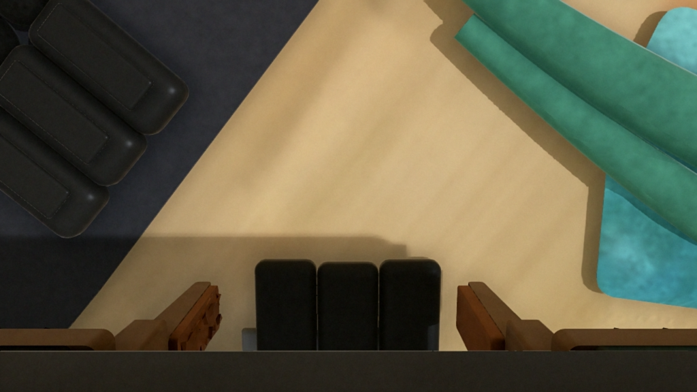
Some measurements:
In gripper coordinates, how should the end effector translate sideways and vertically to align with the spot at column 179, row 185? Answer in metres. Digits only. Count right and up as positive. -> (-0.047, 0.031)
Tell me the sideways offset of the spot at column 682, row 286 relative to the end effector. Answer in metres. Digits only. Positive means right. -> 0.097
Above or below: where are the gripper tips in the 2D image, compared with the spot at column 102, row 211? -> below
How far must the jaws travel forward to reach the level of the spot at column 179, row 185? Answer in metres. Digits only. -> 0.015
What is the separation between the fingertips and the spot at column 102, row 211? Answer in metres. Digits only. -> 0.074
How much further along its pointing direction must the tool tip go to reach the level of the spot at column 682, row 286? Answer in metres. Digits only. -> 0.005
